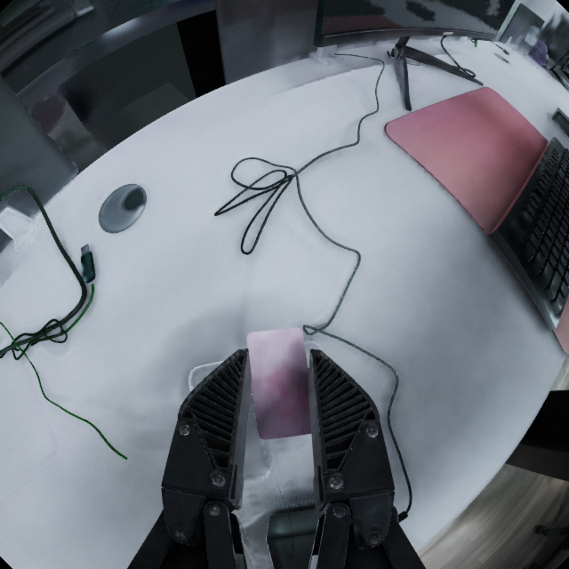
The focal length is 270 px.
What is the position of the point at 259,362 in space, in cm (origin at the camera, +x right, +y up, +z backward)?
(-1.3, -4.1, -13.9)

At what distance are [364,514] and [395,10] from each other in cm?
44.3

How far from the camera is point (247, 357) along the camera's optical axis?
0.122m

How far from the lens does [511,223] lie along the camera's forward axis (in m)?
0.231

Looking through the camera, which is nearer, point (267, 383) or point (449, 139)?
point (267, 383)

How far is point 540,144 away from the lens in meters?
0.322

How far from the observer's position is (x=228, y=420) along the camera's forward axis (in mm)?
93

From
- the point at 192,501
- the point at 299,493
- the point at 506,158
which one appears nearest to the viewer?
the point at 192,501

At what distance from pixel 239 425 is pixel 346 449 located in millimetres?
41

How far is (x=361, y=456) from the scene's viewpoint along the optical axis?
7.9 cm

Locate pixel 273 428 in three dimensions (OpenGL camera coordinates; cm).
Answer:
(-0.6, -7.4, -12.6)

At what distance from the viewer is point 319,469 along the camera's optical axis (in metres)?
0.078

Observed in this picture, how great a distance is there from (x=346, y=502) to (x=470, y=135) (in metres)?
0.467

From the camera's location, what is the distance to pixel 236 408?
0.318 ft

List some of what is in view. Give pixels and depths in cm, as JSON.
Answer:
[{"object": "thin black cord", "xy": [401, 515], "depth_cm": 13.6}]

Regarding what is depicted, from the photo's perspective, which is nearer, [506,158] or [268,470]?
[268,470]

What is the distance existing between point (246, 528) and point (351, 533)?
14.3 centimetres

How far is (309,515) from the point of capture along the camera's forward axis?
0.142m
